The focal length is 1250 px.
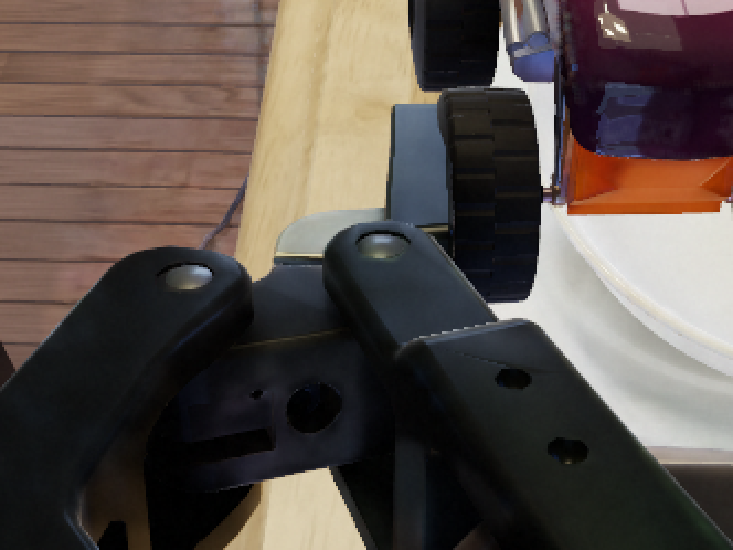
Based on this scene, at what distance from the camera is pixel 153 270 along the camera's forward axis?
0.117 m

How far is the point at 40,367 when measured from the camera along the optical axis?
10.3cm

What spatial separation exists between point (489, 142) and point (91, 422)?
66mm

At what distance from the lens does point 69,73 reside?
165.0 centimetres

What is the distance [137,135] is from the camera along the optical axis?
5.181 ft

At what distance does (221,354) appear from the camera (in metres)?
0.113

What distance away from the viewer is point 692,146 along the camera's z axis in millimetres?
137

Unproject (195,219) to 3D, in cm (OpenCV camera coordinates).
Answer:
(-20.5, -6.7, 149.7)

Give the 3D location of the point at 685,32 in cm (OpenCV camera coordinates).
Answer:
(3.5, -2.7, 13.4)

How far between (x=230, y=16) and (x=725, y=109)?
1.613m

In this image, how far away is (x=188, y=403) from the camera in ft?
0.383

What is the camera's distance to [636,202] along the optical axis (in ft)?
0.508

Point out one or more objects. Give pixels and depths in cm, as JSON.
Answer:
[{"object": "toy monster truck", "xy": [676, 71], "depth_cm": 13.3}]
